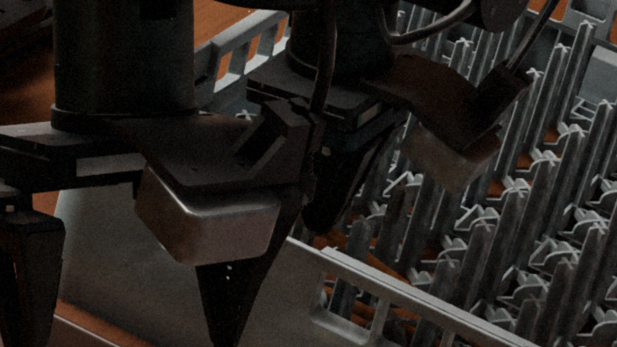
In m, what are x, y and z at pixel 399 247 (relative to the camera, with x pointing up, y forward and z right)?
(-0.046, 1.247, 0.057)

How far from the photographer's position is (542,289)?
122.6 centimetres

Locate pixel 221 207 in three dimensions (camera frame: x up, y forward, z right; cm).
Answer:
(-1.3, 74.7, -3.2)

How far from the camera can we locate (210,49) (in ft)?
4.08

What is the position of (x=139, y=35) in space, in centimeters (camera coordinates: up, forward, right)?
(5.4, 79.5, -6.7)

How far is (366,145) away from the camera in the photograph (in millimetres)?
1088

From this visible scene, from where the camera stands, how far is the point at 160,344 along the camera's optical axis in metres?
1.13

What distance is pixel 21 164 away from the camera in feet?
2.61

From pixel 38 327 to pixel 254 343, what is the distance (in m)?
0.32

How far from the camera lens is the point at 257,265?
33.35 inches

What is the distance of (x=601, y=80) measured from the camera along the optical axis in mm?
1473

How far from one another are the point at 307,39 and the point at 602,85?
1.480 feet

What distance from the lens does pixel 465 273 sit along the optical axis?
115.2cm

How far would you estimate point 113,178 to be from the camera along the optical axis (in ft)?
2.67
